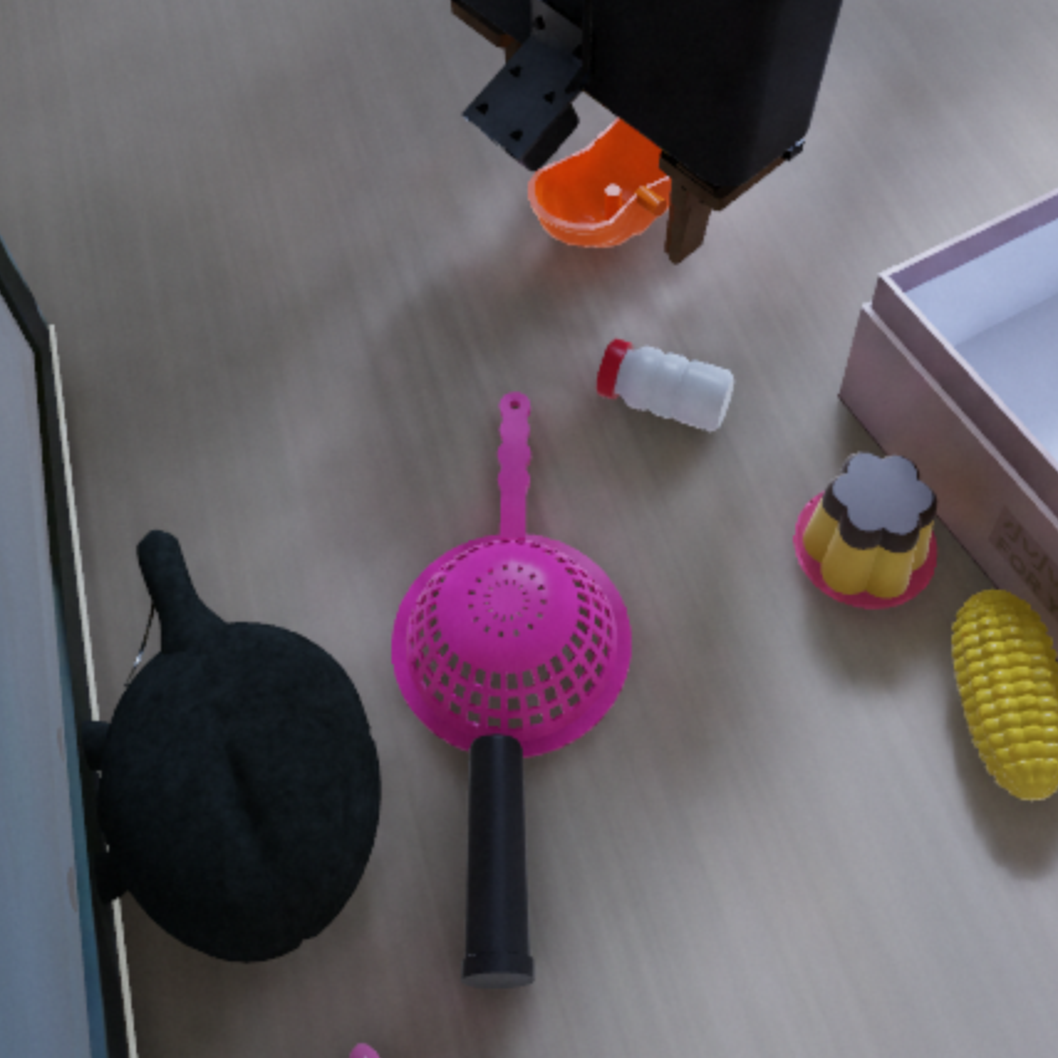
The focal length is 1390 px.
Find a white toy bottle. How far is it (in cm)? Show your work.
Position in the image: (699, 395)
Endpoints: (600, 364), (728, 403)
Span in pixels = sqrt((728 - 600)**2 + (403 - 364)**2) = 134 px
Physical span ~ 4.5 cm
Depth = focal length * physical span / span in pixels = 1390 * 4.5 / 134 = 46.7 cm
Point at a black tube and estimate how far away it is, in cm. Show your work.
Position in the image: (504, 861)
Endpoints: (498, 734), (498, 988)
Span in pixels = 988 - 734 = 254 px
Physical span ~ 6.8 cm
Depth = focal length * physical span / span in pixels = 1390 * 6.8 / 254 = 37.2 cm
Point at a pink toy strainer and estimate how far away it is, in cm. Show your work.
Position in the image: (526, 553)
Endpoints: (448, 550), (631, 640)
Span in pixels = sqrt((631 - 448)**2 + (640 - 550)**2) = 204 px
Physical span ~ 6.7 cm
Depth = focal length * physical span / span in pixels = 1390 * 6.7 / 204 = 45.7 cm
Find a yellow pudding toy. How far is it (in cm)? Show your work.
Position in the image: (863, 529)
Endpoints: (864, 453), (864, 606)
Span in pixels = 606 - 453 = 153 px
Physical span ~ 5.0 cm
Depth = focal length * physical span / span in pixels = 1390 * 5.0 / 153 = 45.4 cm
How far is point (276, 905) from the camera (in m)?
0.349
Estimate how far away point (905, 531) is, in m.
0.417
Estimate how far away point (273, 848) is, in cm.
35.0
